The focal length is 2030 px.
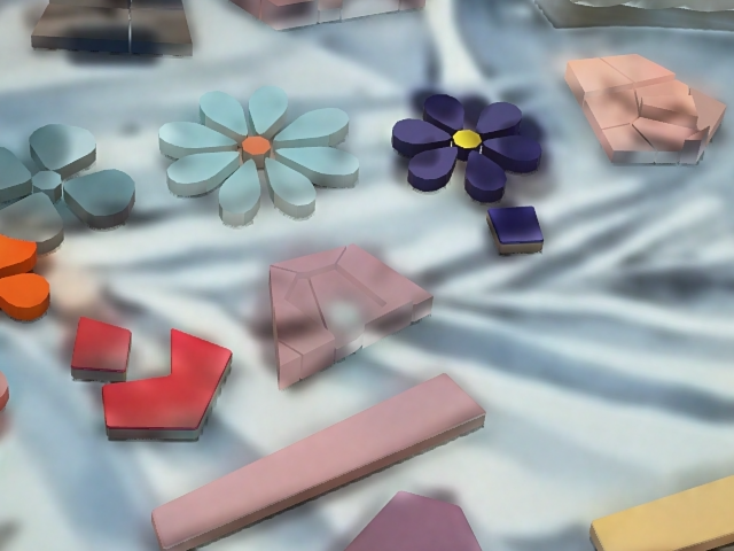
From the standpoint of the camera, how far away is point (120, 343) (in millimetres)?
398

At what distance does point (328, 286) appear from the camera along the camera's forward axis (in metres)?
0.41

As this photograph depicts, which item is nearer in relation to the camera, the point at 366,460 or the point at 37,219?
the point at 366,460

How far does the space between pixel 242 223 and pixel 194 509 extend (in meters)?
0.08

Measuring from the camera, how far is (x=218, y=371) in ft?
1.29

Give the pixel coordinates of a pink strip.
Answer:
(233, 498)

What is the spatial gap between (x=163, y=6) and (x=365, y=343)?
4.52 inches

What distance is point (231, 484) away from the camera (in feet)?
1.23

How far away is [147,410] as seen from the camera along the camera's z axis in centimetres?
38.6

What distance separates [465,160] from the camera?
45.0 centimetres

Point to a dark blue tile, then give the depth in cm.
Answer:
(509, 220), 43.2 cm

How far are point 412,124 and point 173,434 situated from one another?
0.340 ft

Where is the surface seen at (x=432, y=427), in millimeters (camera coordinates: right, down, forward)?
(13, 29, 388)

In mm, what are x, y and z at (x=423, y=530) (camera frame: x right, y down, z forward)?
(10, 46, 370)

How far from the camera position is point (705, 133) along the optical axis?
1.486ft

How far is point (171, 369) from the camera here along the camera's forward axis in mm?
394

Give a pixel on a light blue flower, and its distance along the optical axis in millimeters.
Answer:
(298,150), 443 millimeters

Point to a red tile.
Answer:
[150,403]

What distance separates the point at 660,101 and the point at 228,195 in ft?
0.34

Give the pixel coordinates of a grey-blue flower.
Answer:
(68, 153)

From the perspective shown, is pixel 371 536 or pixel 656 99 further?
pixel 656 99

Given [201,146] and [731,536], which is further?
[201,146]
